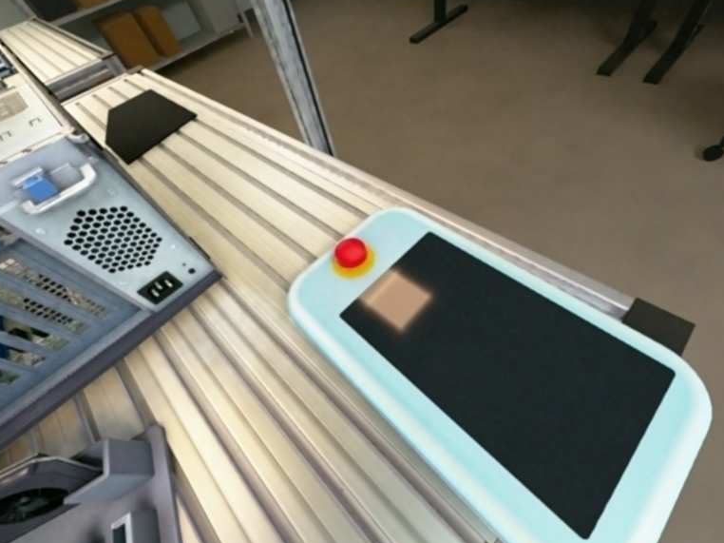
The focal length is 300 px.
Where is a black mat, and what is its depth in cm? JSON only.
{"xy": [144, 132], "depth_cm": 55.9}
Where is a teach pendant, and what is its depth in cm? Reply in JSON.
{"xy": [543, 468], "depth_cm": 15.9}
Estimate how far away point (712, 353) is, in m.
0.81
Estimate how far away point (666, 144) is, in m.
1.26
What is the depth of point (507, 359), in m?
0.19
